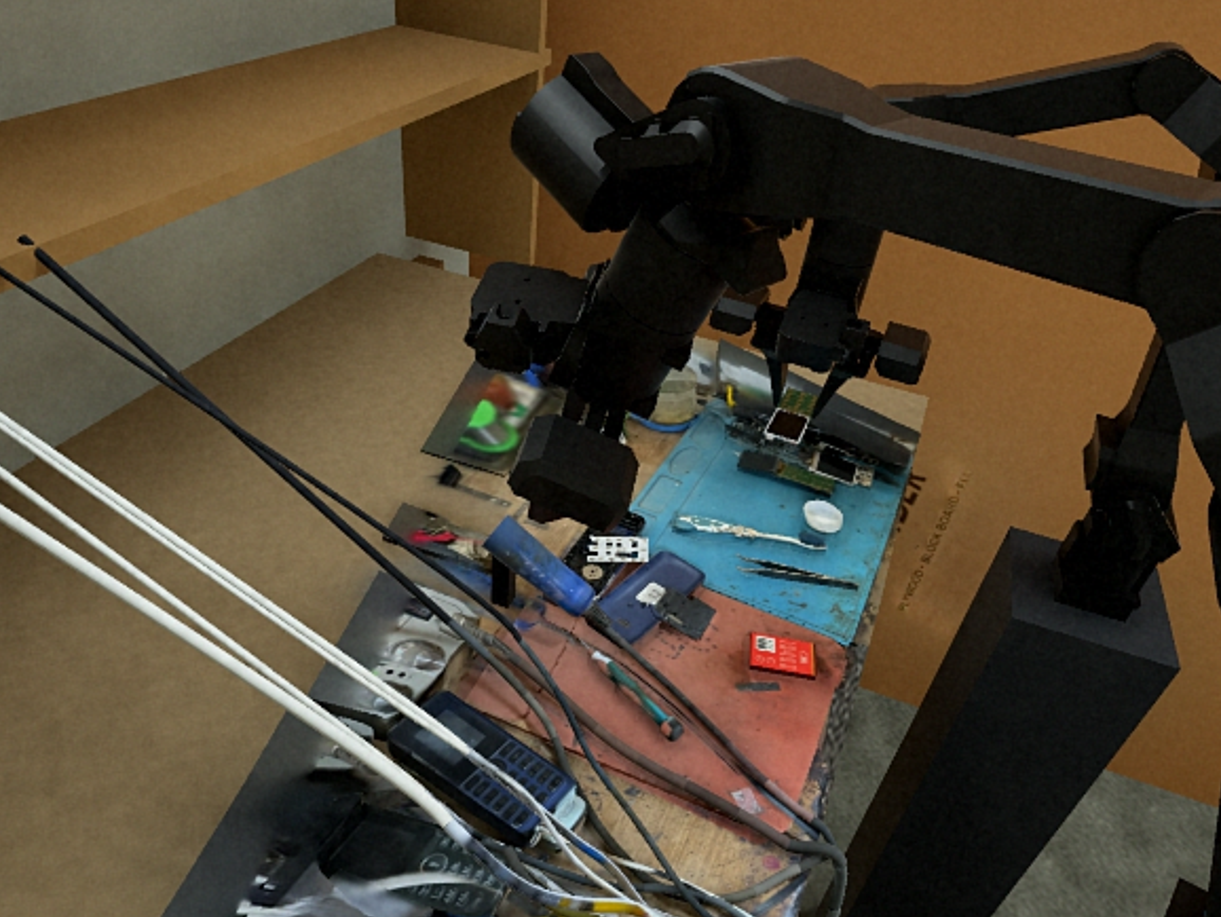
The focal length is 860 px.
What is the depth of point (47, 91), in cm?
69.2
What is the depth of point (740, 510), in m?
0.829
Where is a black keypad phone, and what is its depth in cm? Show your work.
Position in the image: (412, 863)
Edges: (342, 835), (504, 899)
Apparent size = √((504 - 342)² + (899 - 835)²) = 174 px
Real size ≈ 10.7 cm
Distance from the camera = focal length × real size / apparent size = 860 × 10.7 / 174 = 52.9 cm
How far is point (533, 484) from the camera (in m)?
0.431
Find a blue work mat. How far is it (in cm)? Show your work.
Position in the image: (708, 472)
Edges: (648, 481), (880, 561)
Apparent size = √((880 - 648)² + (561 - 481)²) = 245 px
Real size ≈ 23.2 cm
Distance from the camera = focal length × real size / apparent size = 860 × 23.2 / 245 = 81.4 cm
